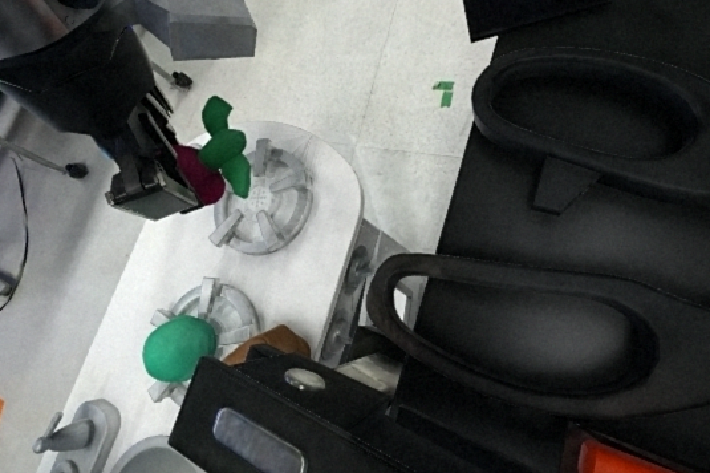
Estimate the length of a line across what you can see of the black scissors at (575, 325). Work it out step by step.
True size ≈ 2.9 cm
Edge pixels: (566, 415), (582, 271)
Size in the image = √((582 − 566)² + (415 − 271)²) = 145 px
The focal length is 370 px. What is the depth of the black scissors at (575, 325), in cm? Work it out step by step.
Depth = focal length × true size ÷ size in the image = 370 × 2.9 ÷ 145 = 7.4 cm
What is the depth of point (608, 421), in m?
0.079
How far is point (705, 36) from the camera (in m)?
0.095
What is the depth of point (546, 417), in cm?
8.3
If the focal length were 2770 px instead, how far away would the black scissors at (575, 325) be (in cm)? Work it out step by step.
Depth = focal length × true size ÷ size in the image = 2770 × 2.9 ÷ 145 = 55.4 cm
